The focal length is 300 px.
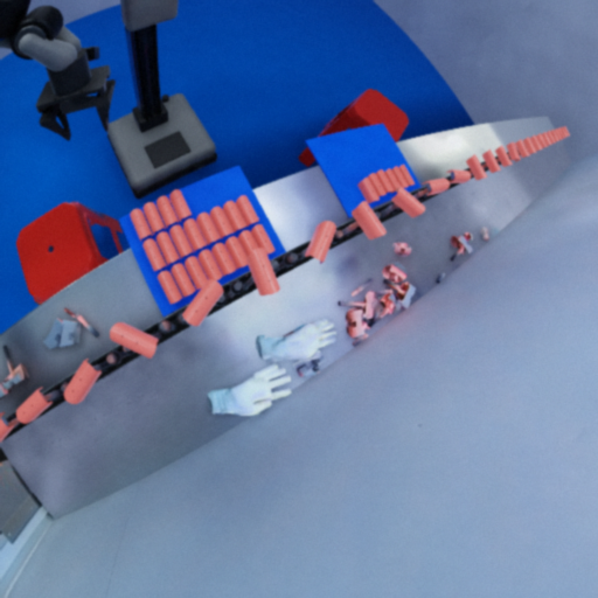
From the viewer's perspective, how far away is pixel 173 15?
22.03 inches

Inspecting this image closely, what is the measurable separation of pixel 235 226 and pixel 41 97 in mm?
504

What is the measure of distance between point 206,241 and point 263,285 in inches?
11.34

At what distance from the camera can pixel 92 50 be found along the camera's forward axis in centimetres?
24.6

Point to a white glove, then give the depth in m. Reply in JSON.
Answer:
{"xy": [301, 342], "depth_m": 0.695}

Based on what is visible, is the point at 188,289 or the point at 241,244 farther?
the point at 241,244

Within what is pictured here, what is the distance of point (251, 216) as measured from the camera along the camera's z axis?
2.249 ft

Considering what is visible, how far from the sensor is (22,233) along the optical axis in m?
0.732

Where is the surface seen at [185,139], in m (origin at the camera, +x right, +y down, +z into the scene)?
(-0.574, -0.803, 1.271)

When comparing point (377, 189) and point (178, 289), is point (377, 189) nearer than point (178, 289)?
No

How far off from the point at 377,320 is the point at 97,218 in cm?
115.3

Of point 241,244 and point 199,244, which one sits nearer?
point 199,244

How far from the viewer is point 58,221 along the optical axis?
0.788m

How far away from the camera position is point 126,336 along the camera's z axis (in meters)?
0.385

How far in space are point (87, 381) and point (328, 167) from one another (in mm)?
790

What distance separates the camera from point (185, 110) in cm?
127.8

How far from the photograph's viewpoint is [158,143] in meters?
1.219

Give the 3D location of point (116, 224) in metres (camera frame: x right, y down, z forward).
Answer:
(-0.918, -0.372, 1.264)
